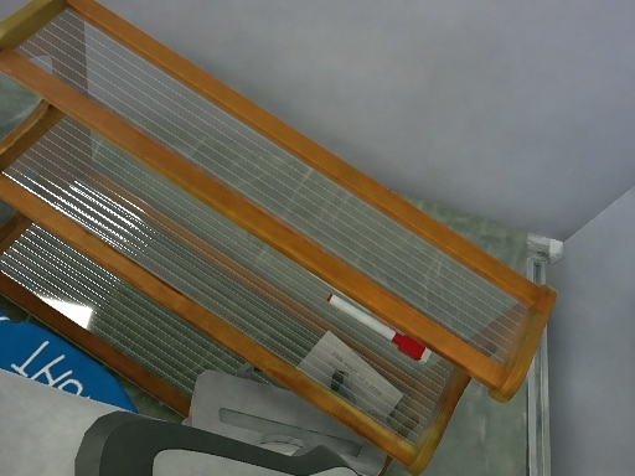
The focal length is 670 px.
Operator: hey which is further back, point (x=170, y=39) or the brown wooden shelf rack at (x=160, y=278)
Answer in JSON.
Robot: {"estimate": "point (x=170, y=39)"}
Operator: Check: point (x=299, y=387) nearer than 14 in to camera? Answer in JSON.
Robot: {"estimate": false}
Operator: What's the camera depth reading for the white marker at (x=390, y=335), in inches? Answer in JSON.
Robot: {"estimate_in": 25.7}
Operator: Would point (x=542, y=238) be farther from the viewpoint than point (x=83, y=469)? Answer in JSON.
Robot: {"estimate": true}
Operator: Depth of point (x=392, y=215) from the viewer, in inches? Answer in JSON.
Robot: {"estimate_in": 22.1}
